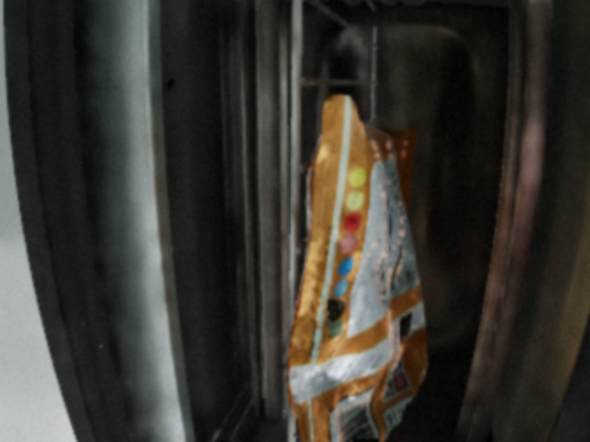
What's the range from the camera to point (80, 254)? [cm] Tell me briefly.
Estimated at 12.4 cm.
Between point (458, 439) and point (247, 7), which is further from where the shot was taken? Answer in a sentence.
The farther one is point (458, 439).
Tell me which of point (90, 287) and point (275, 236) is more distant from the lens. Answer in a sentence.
The more distant is point (275, 236).
